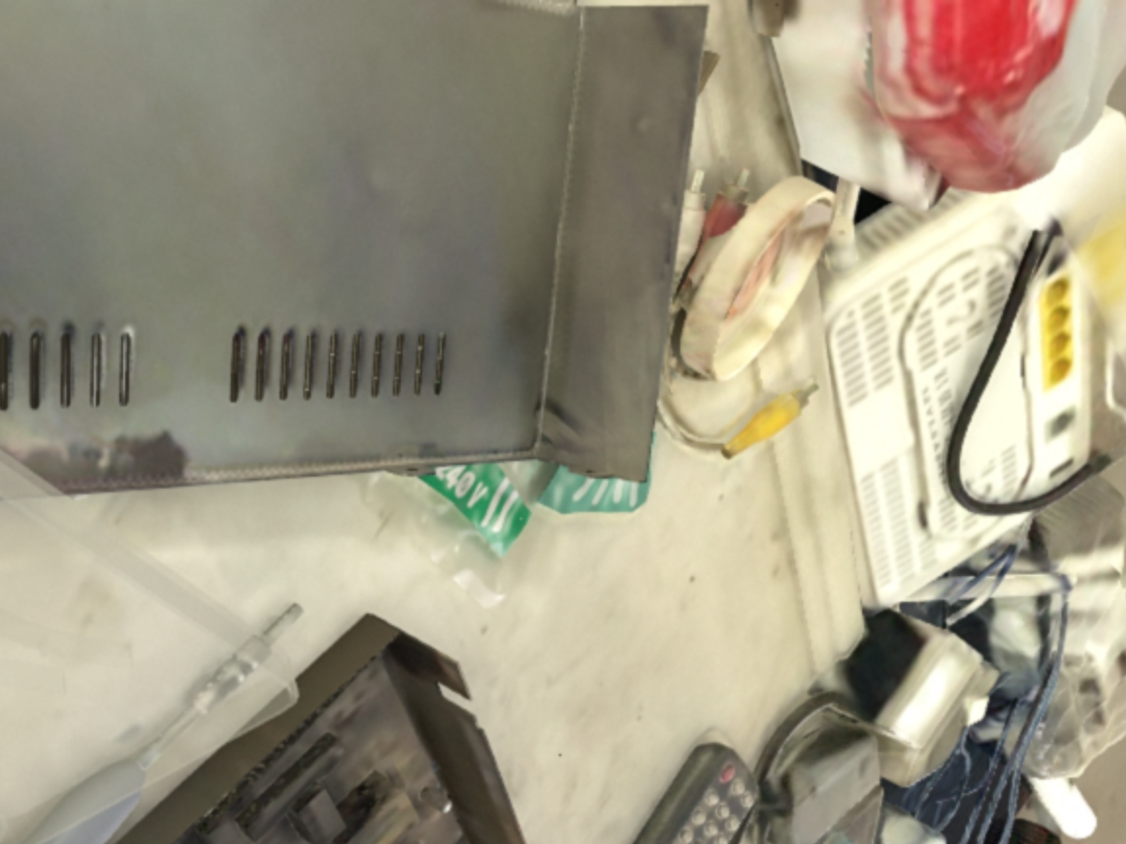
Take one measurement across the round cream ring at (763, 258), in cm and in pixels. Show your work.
Real size ~ 7.0 cm
Edge pixels: (692, 368), (806, 177)
Size in pixels = sqrt((806 - 692)**2 + (368 - 177)**2) = 222 px
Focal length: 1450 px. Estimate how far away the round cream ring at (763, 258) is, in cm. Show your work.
Depth = focal length * real size / size in pixels = 1450 * 7.0 / 222 = 45.7 cm
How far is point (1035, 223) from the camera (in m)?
0.58
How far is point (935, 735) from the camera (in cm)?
72.1
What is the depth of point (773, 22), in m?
0.45
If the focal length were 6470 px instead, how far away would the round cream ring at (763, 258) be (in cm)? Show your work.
Depth = focal length * real size / size in pixels = 6470 * 7.0 / 222 = 204.0 cm
